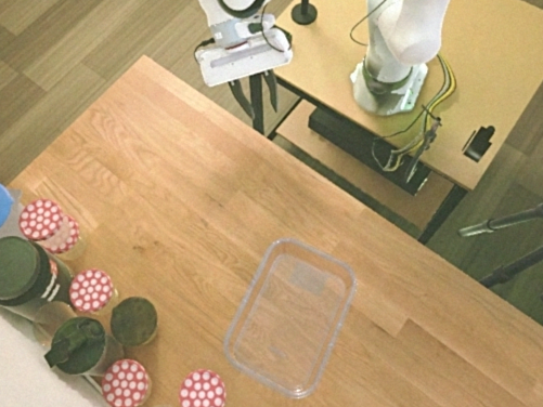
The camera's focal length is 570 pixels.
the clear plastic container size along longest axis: 27.7 cm
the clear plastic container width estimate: 19.4 cm
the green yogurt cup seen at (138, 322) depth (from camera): 110.4 cm
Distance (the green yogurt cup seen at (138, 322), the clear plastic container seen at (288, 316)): 30.7 cm
